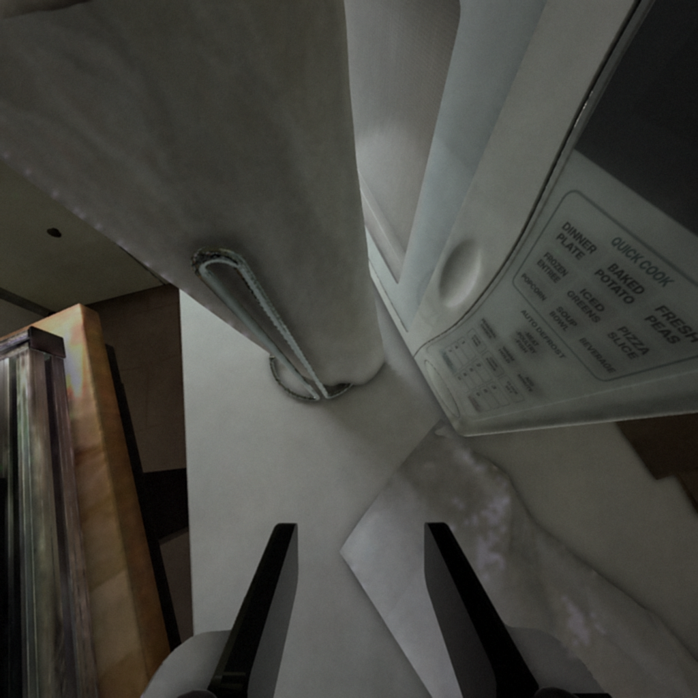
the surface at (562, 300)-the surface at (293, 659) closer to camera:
the surface at (562, 300)
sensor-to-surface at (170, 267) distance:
8 cm
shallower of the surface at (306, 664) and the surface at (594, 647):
the surface at (594, 647)
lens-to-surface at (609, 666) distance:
16 cm
